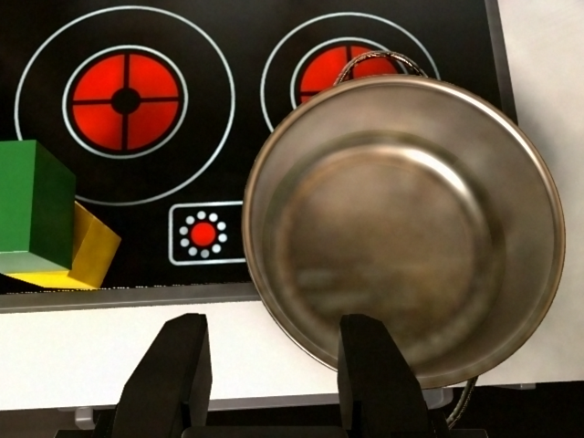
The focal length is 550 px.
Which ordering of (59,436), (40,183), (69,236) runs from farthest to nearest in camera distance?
(69,236)
(40,183)
(59,436)

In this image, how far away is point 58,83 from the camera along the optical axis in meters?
0.271

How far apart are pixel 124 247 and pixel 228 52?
11.0 centimetres

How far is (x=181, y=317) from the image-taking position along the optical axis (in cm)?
15.3

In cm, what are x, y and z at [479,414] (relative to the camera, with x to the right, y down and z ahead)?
(26.2, 27.4, 76.6)

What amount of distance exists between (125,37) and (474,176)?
7.30 inches

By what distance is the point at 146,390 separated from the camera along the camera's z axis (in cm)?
12.6

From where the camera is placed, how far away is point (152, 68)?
0.274 meters

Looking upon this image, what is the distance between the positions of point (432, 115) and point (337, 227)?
0.065 meters

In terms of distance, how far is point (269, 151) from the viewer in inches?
8.24

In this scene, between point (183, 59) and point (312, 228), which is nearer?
point (312, 228)

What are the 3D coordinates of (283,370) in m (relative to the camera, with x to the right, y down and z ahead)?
(-0.004, 0.067, 0.243)

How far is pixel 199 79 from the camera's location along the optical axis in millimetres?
273

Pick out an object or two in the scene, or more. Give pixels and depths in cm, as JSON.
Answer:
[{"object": "yellow block", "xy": [91, 268], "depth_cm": 22.9}, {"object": "silver pot", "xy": [441, 168], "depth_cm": 26.0}]

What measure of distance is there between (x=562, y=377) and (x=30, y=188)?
230mm

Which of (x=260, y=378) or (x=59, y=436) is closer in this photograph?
(x=59, y=436)

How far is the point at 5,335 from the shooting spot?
0.802 feet

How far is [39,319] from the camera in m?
0.246
